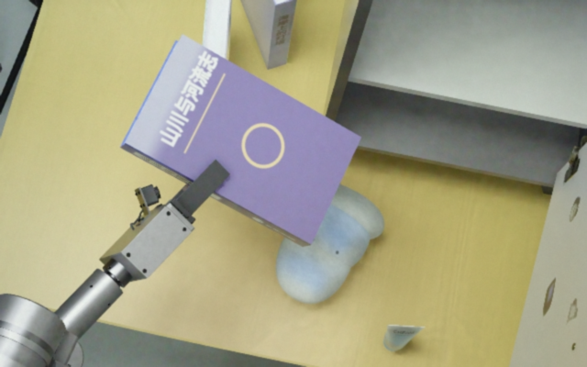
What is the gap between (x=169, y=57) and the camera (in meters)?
1.561

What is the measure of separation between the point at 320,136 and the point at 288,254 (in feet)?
1.040

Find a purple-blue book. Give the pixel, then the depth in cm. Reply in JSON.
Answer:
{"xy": [179, 113], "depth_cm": 152.1}

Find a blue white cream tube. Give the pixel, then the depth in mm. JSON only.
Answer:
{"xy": [399, 340], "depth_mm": 1814}

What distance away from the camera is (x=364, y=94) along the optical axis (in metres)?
1.861

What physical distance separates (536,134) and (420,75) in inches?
11.52

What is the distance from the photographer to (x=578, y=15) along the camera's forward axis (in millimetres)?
1701

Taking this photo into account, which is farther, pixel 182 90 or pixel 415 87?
pixel 415 87

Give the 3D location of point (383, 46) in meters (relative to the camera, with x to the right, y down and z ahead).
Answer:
(0.122, -0.186, 1.666)

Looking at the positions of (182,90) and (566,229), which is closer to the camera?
(182,90)

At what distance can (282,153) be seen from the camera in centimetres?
155.9

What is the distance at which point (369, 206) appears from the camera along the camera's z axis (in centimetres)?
184.0

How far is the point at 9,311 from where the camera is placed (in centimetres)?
114.5

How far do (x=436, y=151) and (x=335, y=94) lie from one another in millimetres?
251

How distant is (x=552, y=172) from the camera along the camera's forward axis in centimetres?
184.8

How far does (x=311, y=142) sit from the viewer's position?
1573mm

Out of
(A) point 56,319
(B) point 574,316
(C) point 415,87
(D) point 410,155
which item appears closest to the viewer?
(A) point 56,319

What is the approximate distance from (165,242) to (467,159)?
1.919ft

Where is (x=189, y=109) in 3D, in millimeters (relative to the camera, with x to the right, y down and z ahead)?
(-129, -92, 1526)
